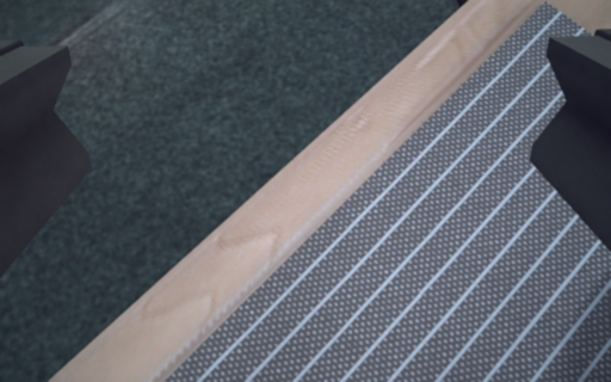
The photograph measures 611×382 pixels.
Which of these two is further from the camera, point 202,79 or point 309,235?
point 202,79

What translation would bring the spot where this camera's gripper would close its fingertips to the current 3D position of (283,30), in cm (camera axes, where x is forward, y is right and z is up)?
(95.9, -4.1, 27.2)

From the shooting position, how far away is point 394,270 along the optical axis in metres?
0.232

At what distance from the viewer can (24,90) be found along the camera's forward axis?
0.257 ft

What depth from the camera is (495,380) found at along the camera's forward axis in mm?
218

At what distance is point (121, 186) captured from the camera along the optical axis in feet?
3.154

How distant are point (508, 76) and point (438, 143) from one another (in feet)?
0.155

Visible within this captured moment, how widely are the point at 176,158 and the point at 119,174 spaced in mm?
95

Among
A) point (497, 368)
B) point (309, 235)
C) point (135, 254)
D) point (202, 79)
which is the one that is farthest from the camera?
point (202, 79)

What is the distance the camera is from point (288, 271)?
0.762 feet

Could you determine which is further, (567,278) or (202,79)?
(202,79)

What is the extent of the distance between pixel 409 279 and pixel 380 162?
52 mm

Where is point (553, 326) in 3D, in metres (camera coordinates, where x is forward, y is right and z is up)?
(0.225, 0.095, -0.052)

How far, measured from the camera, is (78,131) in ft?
3.267

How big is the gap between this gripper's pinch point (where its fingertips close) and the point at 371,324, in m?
0.139

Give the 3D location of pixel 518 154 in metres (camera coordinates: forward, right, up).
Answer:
(0.250, 0.090, 0.015)

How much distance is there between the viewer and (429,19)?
3.527ft

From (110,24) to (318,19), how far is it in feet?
1.241

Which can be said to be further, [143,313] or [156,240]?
[156,240]

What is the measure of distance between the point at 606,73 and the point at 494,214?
17.2 centimetres

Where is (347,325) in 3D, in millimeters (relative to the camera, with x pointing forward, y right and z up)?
(225, 16, -51)

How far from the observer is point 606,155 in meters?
0.081

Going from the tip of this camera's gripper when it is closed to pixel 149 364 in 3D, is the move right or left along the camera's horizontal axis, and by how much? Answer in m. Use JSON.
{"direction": "left", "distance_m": 0.059}

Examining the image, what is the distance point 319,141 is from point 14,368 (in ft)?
2.615

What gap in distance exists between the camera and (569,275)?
9.12 inches

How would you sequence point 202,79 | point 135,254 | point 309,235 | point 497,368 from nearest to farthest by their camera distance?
point 497,368 → point 309,235 → point 135,254 → point 202,79

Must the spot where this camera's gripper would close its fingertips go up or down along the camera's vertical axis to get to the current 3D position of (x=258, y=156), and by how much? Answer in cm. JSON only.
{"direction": "up", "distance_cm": 3.7}
